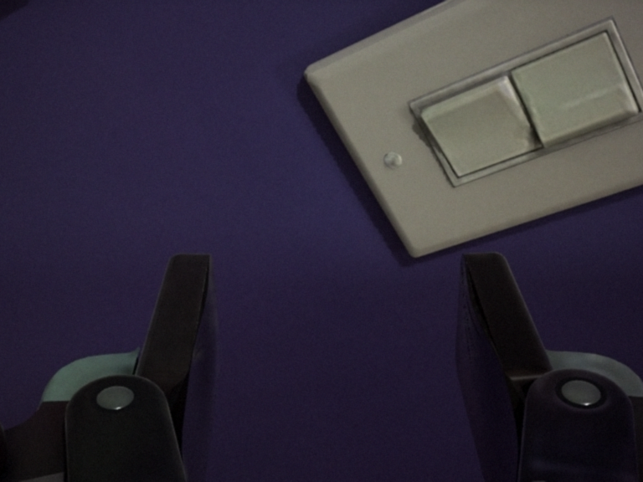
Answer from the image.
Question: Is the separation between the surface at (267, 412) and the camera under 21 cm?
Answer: no

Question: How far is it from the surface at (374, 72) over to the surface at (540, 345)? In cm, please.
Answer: 19.3

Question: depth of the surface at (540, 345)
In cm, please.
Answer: 12.4

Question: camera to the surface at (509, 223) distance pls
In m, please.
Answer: 0.323

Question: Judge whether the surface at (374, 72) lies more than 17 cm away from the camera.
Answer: yes

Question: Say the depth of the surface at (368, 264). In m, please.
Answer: 0.359

